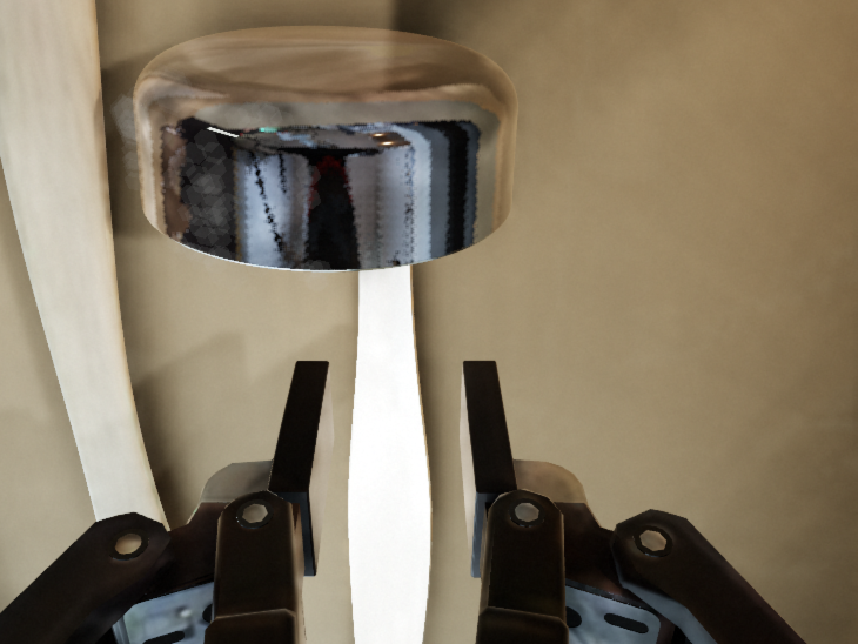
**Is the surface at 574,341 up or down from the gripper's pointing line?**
Down

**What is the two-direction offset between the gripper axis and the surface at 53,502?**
Left: 9.1 cm, down: 4.9 cm

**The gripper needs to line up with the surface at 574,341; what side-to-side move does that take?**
Right: 5.3 cm

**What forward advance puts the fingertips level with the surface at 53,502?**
1.8 cm

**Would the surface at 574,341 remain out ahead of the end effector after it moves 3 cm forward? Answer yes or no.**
Yes

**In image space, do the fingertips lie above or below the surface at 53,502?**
Above

